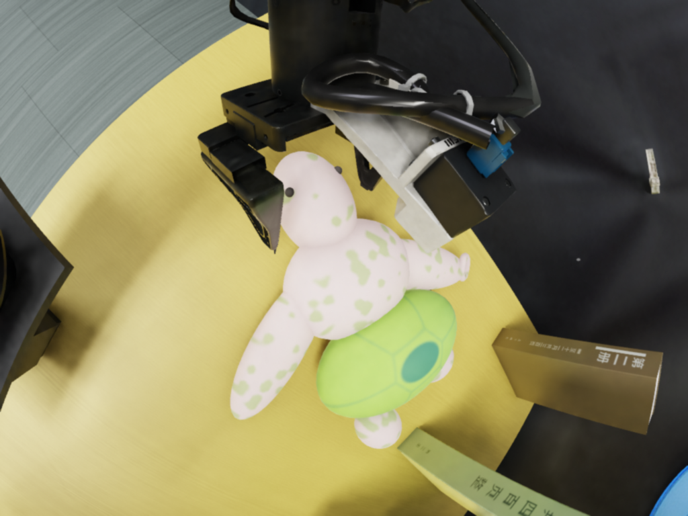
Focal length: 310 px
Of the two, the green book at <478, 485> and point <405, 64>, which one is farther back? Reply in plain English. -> My answer is point <405, 64>.
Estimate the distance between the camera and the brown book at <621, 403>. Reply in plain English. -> Roughly 268 millimetres.
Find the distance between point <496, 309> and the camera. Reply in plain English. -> Roughly 446 millimetres.
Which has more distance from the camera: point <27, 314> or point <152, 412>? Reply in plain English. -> The farther one is point <152, 412>.
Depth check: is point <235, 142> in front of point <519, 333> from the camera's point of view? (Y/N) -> Y
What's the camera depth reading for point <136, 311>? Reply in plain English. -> It's about 236 millimetres away.
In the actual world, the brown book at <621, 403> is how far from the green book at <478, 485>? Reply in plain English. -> They're about 238 millimetres apart.
